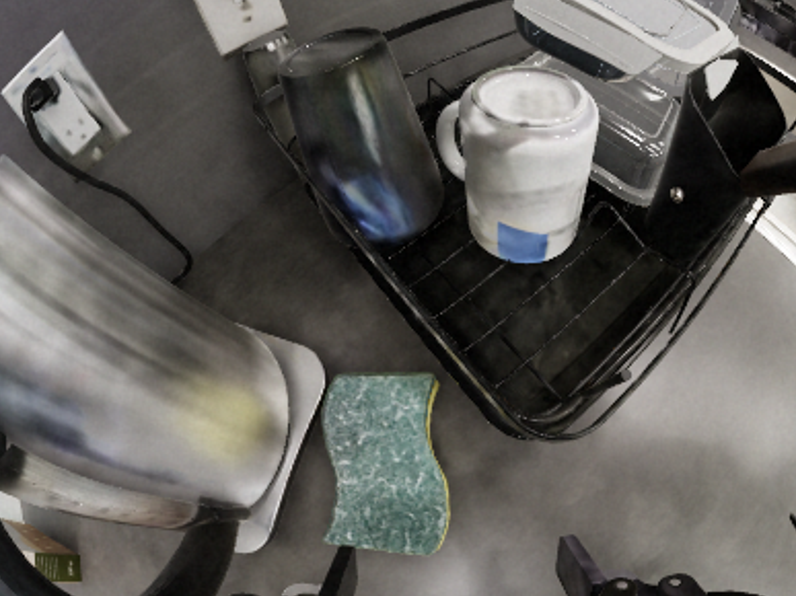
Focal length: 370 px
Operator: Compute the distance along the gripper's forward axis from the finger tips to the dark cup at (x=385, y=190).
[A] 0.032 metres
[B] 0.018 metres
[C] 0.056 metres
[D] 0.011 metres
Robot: [C]
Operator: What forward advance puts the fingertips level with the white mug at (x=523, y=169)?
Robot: 0.007 metres
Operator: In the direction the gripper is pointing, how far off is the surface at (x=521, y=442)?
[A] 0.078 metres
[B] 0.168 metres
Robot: [A]
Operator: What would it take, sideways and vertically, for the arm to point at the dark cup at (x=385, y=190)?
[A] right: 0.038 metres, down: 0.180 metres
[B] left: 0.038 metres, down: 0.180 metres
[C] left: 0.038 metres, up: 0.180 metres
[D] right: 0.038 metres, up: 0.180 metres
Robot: [C]
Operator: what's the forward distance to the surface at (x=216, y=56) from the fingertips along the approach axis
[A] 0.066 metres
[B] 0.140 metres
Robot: [A]
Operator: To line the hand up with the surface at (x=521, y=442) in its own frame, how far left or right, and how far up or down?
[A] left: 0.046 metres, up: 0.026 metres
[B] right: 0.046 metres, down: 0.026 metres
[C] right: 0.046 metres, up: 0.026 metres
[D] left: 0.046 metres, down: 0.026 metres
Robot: [C]
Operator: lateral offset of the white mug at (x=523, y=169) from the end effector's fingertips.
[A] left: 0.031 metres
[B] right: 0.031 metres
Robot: [B]
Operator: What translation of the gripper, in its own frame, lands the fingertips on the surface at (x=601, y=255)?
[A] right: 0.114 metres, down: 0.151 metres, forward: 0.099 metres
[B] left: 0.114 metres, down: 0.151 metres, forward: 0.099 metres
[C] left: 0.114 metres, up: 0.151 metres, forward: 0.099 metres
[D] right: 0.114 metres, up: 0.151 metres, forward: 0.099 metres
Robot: [D]
